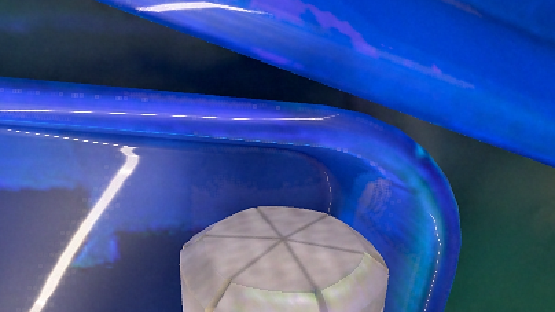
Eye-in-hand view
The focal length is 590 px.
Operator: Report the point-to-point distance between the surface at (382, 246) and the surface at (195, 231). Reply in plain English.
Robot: A straight line from the surface at (382, 246) to the surface at (195, 231) would be 4.4 cm long.
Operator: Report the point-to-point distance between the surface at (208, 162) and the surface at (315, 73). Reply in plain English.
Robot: A straight line from the surface at (208, 162) to the surface at (315, 73) would be 4.5 cm long.
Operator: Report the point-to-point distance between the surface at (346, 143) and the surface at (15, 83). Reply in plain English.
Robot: A straight line from the surface at (346, 143) to the surface at (15, 83) would be 5.6 cm long.
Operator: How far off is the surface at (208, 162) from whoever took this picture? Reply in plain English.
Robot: The surface at (208, 162) appears at a camera distance of 13.2 cm.
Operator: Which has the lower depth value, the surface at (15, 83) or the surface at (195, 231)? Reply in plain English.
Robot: The nearer to the camera, of the surface at (15, 83) and the surface at (195, 231), is the surface at (15, 83).
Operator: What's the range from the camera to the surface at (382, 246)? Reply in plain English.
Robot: The image puts the surface at (382, 246) at a depth of 12.5 cm.
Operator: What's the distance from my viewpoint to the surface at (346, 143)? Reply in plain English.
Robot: From the viewpoint of this photo, the surface at (346, 143) is 10.2 cm away.
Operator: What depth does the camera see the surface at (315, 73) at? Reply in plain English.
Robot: Along the camera's viewing axis, the surface at (315, 73) is 9.6 cm out.
